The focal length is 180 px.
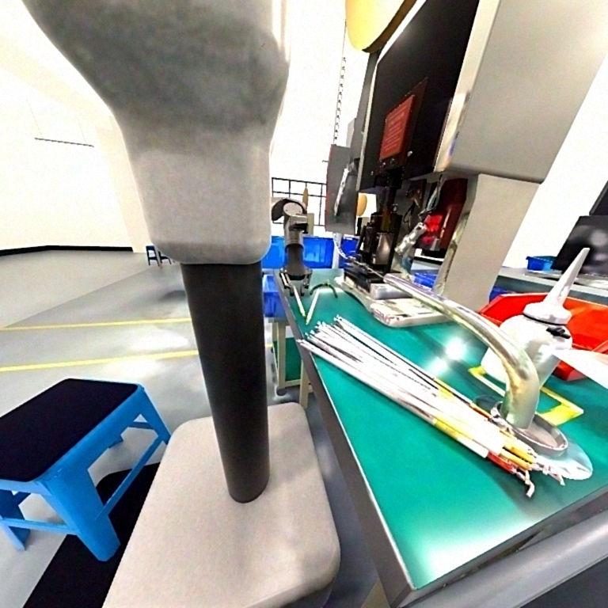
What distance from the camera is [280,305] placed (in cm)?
90.5

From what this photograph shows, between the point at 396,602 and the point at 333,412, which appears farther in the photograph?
the point at 333,412

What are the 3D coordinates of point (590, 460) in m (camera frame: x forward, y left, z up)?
(0.159, -0.251, -0.137)

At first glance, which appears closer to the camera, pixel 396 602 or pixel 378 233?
pixel 396 602

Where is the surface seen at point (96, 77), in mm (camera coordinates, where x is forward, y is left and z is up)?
(149, 171, 186)

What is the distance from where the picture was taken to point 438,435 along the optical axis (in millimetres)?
173

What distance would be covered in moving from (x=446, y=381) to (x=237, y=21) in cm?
40.5

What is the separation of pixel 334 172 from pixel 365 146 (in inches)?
8.00

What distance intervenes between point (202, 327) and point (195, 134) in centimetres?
24.6

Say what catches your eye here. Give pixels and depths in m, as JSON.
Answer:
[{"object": "white sleeved rod", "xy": [460, 397], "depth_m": 0.205}, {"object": "crimping press", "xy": [483, 179], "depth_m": 0.294}, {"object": "stool", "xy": [81, 412], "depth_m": 0.548}, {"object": "white plastic squeeze bottle", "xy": [537, 327], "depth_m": 0.207}]

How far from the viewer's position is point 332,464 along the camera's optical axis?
0.825 meters

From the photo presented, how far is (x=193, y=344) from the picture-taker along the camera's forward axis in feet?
5.198

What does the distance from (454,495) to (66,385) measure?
1080mm

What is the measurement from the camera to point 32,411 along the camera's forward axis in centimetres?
54.6

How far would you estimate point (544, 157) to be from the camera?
0.303 meters

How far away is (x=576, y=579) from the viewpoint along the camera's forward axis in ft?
0.612

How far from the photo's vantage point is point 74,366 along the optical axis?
128.8 centimetres

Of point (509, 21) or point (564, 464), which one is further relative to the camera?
point (509, 21)
